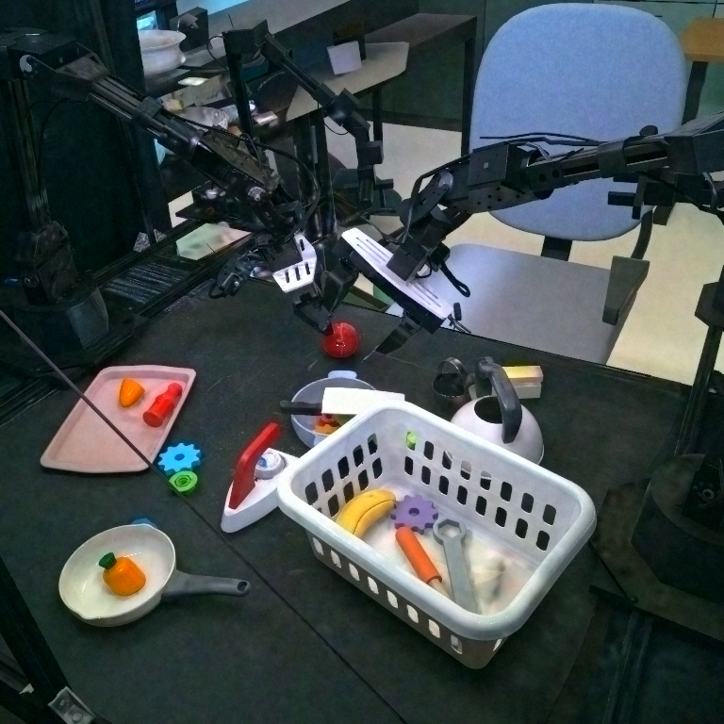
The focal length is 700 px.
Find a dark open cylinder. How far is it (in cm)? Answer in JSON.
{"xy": [453, 379], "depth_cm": 97.2}
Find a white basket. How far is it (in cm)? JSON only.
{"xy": [494, 552], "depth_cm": 74.8}
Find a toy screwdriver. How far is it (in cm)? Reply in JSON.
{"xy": [408, 543], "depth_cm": 73.7}
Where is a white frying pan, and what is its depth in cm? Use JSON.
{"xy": [83, 602], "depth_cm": 72.1}
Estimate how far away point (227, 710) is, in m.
0.626
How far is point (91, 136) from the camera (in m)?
1.225
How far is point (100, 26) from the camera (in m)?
1.154
